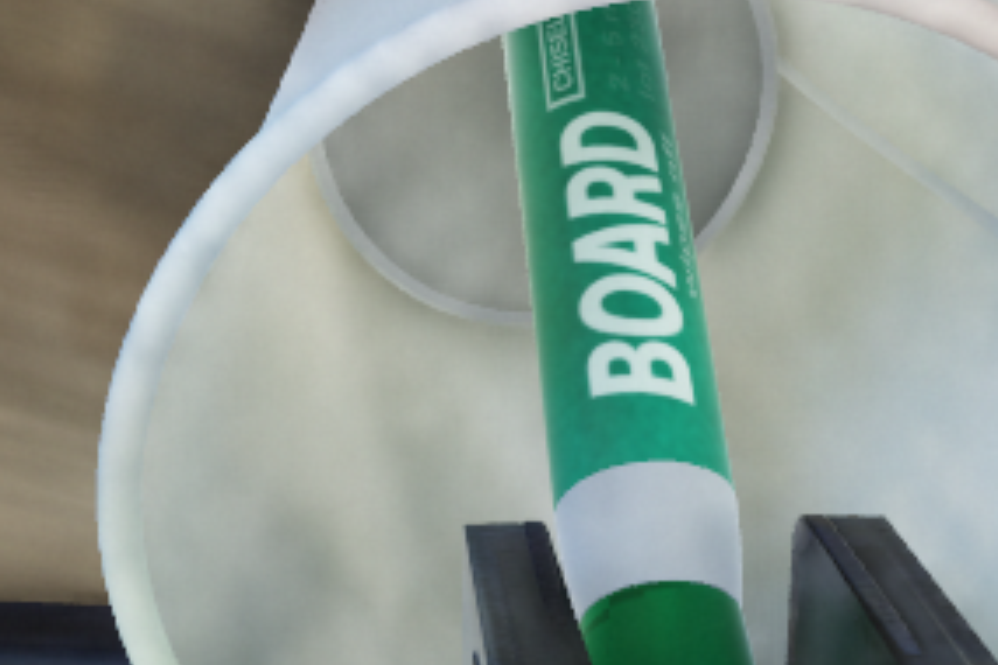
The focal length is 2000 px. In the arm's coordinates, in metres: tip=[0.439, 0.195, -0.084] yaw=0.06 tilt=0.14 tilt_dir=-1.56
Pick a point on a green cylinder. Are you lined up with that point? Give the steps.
Green cylinder: at (656, 505)
Where the gripper would land: (658, 591)
Error right in the image ≈ 0.000 m
Error up in the image ≈ 0.004 m
Image right, in the arm's axes = (cos(yaw), sin(yaw)) = (cos(0.06), sin(0.06)) = (0.998, 0.060)
Image up, in the arm's axes = (-sin(yaw), cos(yaw)) = (-0.060, 0.998)
Move = error right × image right + error up × image up = 0.000 × (0.998, 0.060) + 0.004 × (-0.060, 0.998) = (0.000, 0.004) m
Target = tip + move = (0.439, 0.195) + (0.000, 0.004) = (0.439, 0.199) m
Length of the move = √(0.000² + 0.004²) = 0.004 m
Lined up (within 0.02 m)? 0.004 < 0.02, so yes
